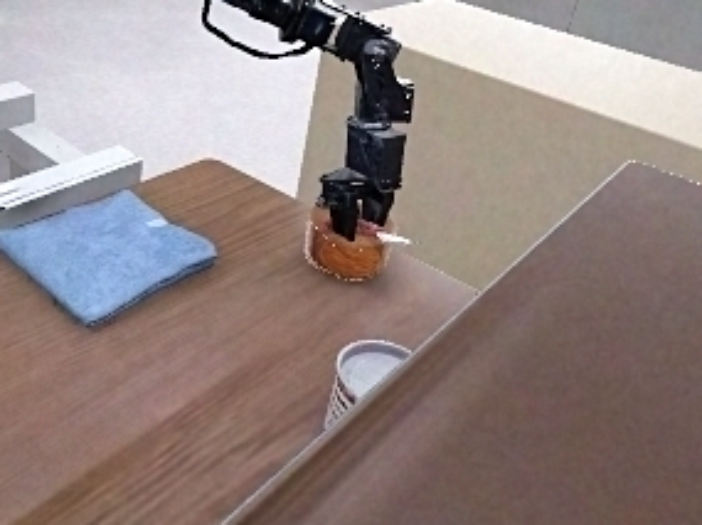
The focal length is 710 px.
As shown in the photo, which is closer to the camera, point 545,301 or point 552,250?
point 545,301

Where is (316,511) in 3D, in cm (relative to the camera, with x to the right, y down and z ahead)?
(-1.6, 10.7, 31.0)

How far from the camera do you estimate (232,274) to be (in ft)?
2.06

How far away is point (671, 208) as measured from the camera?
0.66 meters

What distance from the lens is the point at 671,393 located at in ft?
1.42

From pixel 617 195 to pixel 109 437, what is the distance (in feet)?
1.56

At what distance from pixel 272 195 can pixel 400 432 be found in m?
0.45

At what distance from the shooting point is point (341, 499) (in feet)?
1.05

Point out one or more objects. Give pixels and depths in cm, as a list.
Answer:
- blue napkin (114, 235): 60.9 cm

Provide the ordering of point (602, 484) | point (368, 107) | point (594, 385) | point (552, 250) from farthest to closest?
point (368, 107)
point (552, 250)
point (594, 385)
point (602, 484)

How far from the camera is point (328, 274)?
657 millimetres

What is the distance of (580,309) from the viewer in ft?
1.60

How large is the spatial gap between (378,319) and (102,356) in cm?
23.2

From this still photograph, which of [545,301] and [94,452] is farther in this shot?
[545,301]

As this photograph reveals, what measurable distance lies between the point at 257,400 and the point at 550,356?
200 millimetres

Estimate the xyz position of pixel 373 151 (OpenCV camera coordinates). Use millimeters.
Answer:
(18, -96, 614)

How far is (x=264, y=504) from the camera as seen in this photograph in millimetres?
307

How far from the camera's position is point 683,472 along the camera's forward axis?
38.0cm
